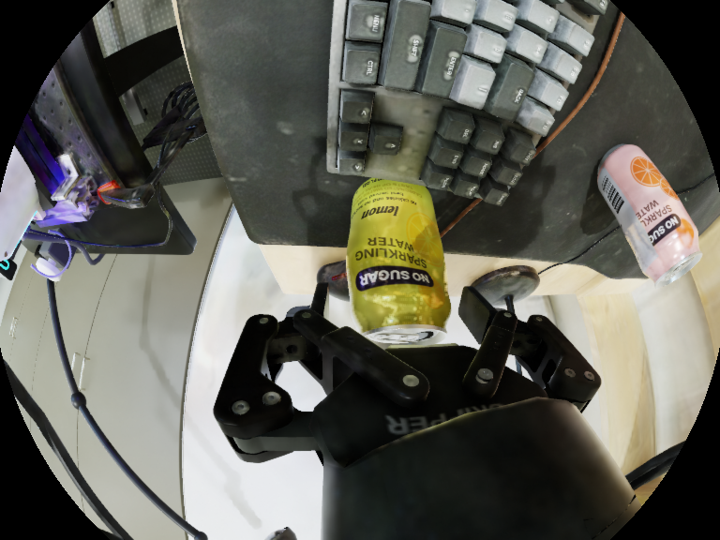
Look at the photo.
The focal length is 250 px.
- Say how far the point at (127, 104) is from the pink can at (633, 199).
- ~137.8 centimeters.
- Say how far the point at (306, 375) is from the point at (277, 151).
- ~60.2 centimeters.
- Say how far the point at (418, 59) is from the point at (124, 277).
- ~122.4 centimeters.
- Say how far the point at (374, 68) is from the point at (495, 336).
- ~13.2 centimeters.
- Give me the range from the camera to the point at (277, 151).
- ~16.7 centimeters.
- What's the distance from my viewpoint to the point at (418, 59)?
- ~8.8 centimeters.
